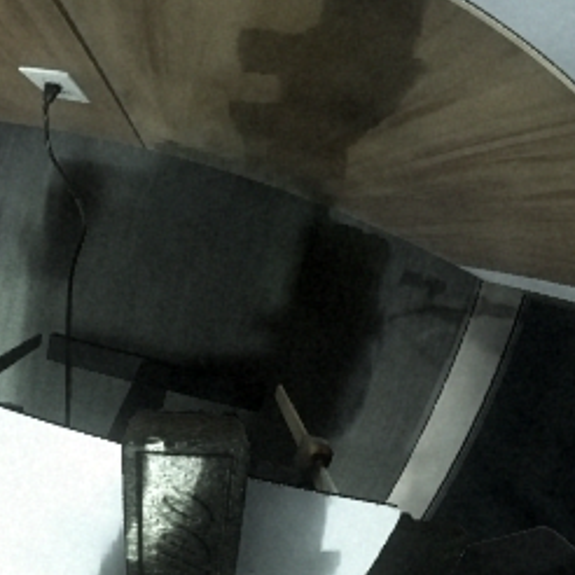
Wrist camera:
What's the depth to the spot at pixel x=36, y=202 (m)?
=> It's about 0.956 m away.
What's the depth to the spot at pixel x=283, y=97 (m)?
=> It's about 0.471 m away.
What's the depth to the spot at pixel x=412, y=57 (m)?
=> It's about 0.299 m away.
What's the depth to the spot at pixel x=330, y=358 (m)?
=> It's about 1.176 m away.
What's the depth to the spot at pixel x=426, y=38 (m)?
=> It's about 0.266 m away.
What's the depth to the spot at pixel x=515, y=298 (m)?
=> It's about 1.292 m away.
